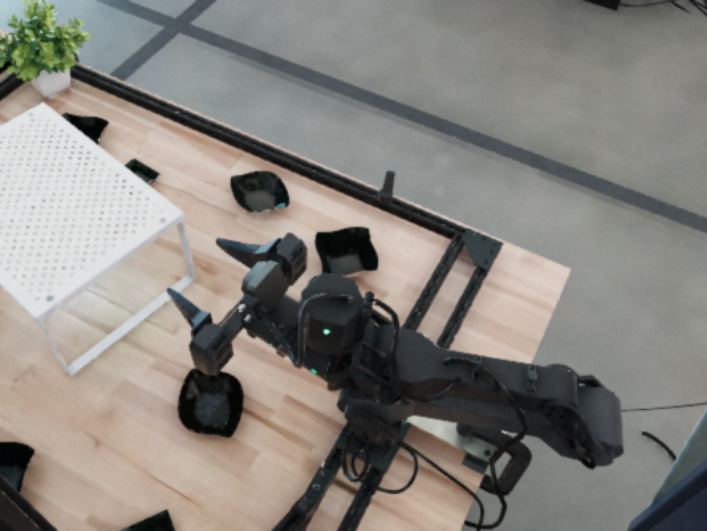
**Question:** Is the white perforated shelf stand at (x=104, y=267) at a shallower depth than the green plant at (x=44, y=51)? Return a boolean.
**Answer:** True

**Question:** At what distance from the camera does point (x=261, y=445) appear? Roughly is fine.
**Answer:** Roughly 0.9 m

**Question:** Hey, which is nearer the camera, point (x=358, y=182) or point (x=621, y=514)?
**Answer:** Point (x=358, y=182)

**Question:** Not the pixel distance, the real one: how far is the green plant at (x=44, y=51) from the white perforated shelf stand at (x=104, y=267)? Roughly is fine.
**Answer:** Roughly 0.5 m

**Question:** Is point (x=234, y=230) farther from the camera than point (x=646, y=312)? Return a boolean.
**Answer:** False

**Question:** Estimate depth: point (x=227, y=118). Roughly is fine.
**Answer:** Roughly 2.4 m

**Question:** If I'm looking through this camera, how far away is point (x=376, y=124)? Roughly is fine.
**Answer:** Roughly 2.4 m

